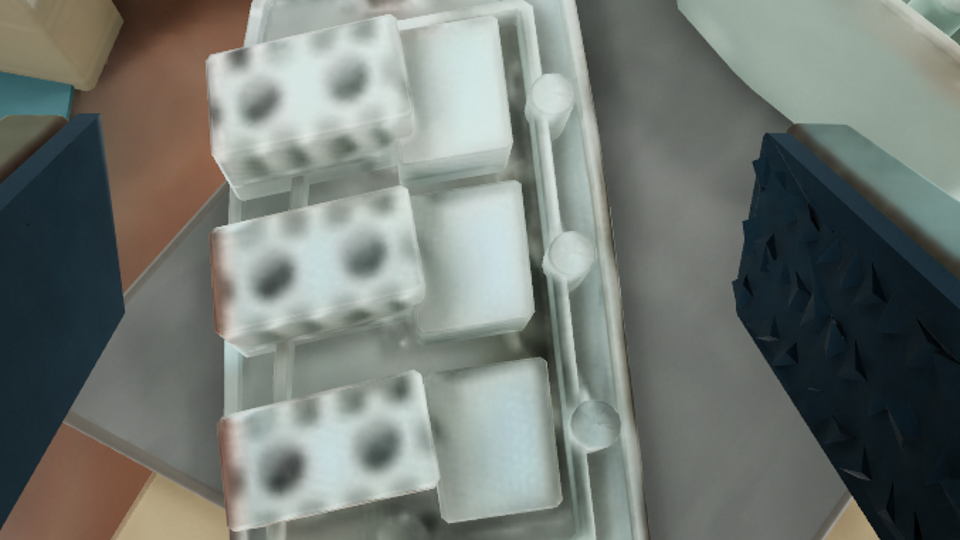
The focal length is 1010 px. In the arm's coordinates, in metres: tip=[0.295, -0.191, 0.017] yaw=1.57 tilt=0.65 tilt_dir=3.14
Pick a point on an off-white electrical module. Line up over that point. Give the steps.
Off-white electrical module: pixel (370, 319)
Going straight down, the gripper lands at: (423, 267)
Offset right in the picture ≈ -0.006 m
Offset up in the picture ≈ -0.005 m
Picture right, in the arm's axes = (cos(yaw), sin(yaw)) = (cos(1.57), sin(1.57)) = (0.001, 1.000)
Picture up, in the arm's axes = (-sin(yaw), cos(yaw)) = (-1.000, 0.001)
Move = offset right × picture right + offset up × picture up = -0.006 × (0.001, 1.000) + (-0.005) × (-1.000, 0.001) = (0.005, -0.006) m
Goal = tip + move = (0.295, -0.191) + (0.005, -0.006) = (0.300, -0.197) m
Length of the move = √(0.005² + (-0.006)²) = 0.008 m
Lined up before moving (within 0.02 m)? 0.008 < 0.02, so yes
